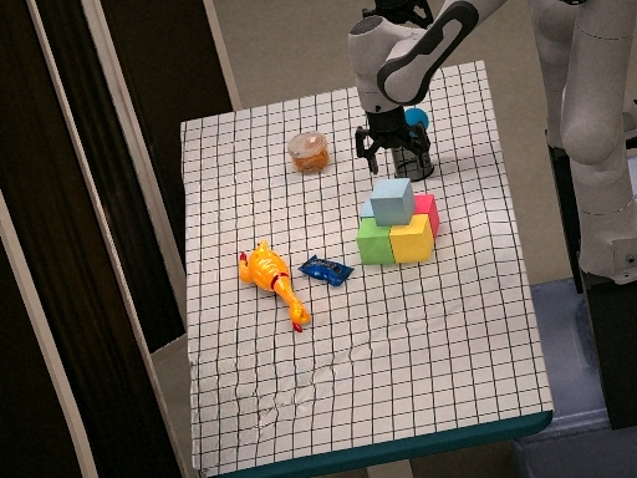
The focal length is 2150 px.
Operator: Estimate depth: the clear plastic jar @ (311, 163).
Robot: 4.79 metres
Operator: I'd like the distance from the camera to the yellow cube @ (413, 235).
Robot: 4.38 metres
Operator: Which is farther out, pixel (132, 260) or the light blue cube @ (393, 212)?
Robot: Pixel (132, 260)
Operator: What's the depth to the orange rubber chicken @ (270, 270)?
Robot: 4.42 metres
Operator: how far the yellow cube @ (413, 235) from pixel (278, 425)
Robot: 0.56 metres
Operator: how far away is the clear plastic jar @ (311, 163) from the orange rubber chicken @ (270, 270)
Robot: 0.45 metres
